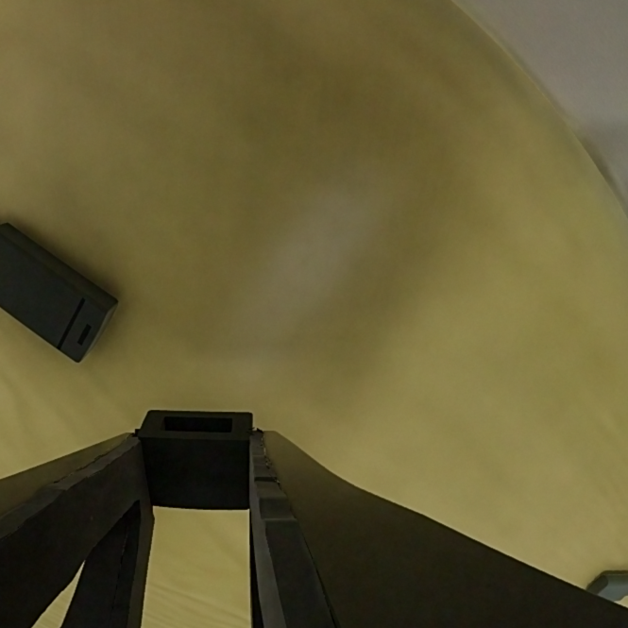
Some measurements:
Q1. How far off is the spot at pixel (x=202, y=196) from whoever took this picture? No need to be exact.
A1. Estimated at 0.09 m.

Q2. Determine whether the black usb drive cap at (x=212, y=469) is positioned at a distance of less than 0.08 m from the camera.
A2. yes

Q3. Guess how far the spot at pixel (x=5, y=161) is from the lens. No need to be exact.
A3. Roughly 0.08 m from the viewpoint.

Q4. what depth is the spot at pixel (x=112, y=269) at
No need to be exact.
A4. It's roughly 0.09 m from the lens.

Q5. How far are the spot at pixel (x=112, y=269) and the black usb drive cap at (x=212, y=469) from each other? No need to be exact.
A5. Around 0.06 m, point to point.

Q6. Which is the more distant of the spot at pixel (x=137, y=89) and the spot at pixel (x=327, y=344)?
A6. It's the spot at pixel (x=327, y=344).

